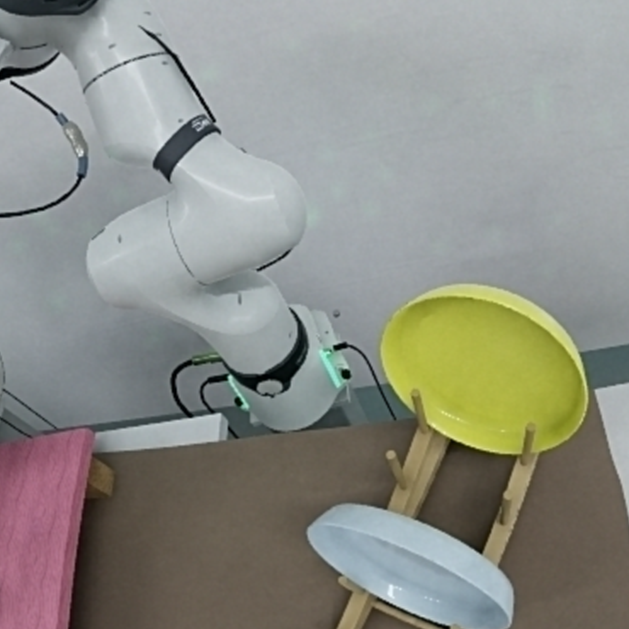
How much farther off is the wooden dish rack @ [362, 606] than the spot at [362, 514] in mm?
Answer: About 98 millimetres
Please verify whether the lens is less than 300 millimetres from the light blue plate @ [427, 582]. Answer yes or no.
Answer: No
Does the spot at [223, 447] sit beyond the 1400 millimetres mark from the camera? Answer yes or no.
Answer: No
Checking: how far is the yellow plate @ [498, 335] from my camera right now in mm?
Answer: About 376 millimetres
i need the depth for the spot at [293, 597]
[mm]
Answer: About 476 millimetres
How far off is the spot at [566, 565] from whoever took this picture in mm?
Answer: About 411 millimetres
